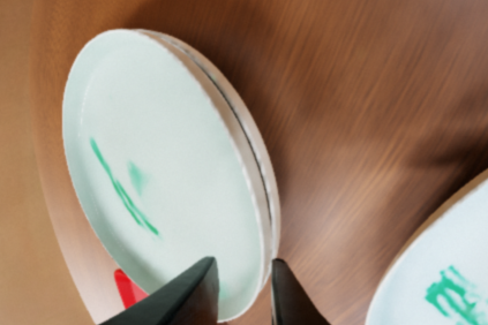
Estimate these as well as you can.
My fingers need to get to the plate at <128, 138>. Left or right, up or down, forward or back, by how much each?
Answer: left by 7.8cm, then up by 2.9cm, then forward by 7.7cm
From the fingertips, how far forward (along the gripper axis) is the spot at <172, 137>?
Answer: ~5.9cm
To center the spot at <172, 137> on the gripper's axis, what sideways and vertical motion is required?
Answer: left by 4.1cm, then up by 3.3cm
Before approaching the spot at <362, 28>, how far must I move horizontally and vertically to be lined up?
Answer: right by 4.3cm, then up by 8.1cm
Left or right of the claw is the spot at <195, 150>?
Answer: left
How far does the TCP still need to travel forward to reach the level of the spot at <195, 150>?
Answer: ~5.2cm
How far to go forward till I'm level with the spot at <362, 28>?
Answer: ~3.7cm
